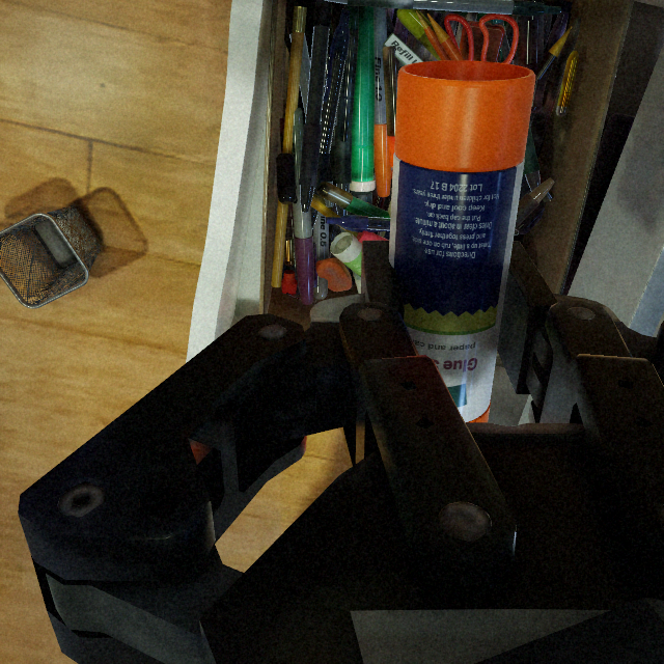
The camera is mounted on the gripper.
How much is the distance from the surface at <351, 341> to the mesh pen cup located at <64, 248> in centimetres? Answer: 87.5 cm
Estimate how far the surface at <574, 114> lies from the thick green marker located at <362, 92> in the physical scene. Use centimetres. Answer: 14.0 cm
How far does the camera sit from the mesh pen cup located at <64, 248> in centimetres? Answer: 90.6 cm
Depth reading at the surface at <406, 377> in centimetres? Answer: 10.2 cm
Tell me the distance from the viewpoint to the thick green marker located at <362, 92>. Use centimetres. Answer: 44.6 cm
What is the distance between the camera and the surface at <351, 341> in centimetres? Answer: 11.8 cm
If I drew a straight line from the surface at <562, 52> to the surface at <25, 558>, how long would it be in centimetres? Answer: 113.0 cm
